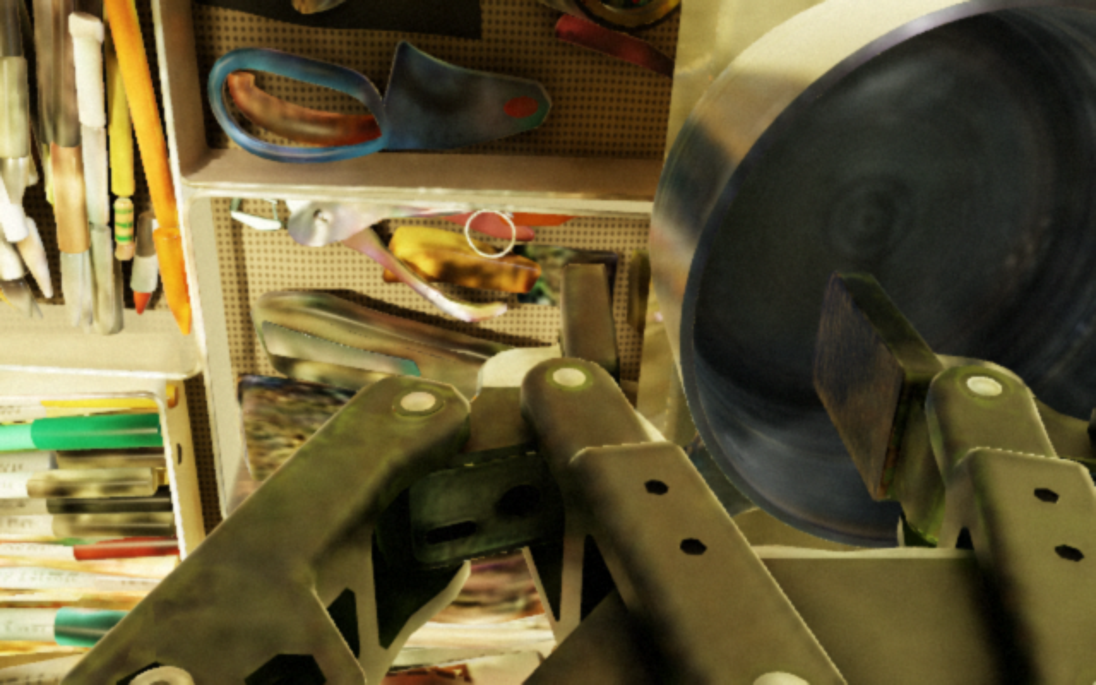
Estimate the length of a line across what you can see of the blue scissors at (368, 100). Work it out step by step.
Real span ≈ 12.6 cm
Edges: (212, 107), (547, 93)
Apparent span = sqrt((547 - 212)^2 + (107 - 93)^2) = 335 px
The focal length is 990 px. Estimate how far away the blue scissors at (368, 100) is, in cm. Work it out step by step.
Depth = focal length * real span / apparent span = 990 * 12.6 / 335 = 37.2 cm
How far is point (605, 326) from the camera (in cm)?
14.2
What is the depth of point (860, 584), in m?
0.094
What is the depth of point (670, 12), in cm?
35.1
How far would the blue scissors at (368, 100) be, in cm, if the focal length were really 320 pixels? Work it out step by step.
Depth = focal length * real span / apparent span = 320 * 12.6 / 335 = 12.0 cm
